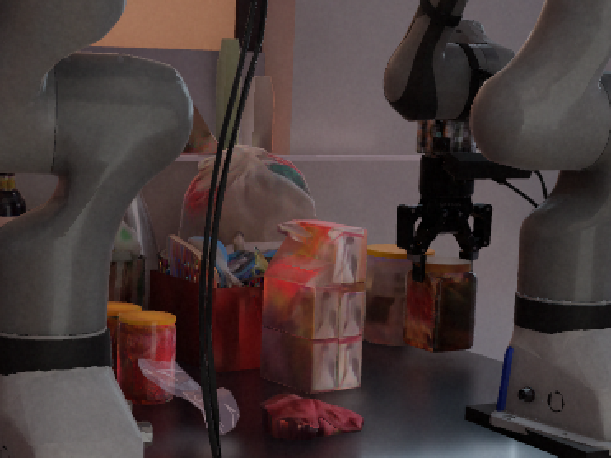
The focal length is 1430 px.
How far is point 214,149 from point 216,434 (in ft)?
3.84

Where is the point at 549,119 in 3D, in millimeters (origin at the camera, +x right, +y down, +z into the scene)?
(252, -113, 1495)

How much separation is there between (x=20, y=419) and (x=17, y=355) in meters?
0.06

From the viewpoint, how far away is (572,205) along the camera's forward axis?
1.57 metres

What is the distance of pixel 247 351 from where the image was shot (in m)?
1.83

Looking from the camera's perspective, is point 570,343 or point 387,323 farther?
point 387,323

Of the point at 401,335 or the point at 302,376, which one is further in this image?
the point at 401,335

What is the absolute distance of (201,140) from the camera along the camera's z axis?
2.34 meters

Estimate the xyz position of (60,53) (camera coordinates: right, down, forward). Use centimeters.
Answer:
(-20.1, -14.4, 116.4)

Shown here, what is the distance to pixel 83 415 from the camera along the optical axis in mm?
1215

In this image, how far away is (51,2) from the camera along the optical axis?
1.13 metres

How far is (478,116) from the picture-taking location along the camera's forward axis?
1.52 meters

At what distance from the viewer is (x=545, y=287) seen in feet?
5.11

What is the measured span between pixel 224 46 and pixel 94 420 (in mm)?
1245

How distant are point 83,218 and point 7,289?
0.301 ft

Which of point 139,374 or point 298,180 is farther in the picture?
point 298,180

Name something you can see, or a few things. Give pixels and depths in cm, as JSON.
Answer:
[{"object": "brown lid jar", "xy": [437, 318], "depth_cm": 192.5}, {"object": "pink cloth", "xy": [275, 420], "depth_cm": 150.2}]

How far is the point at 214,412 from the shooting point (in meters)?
1.23
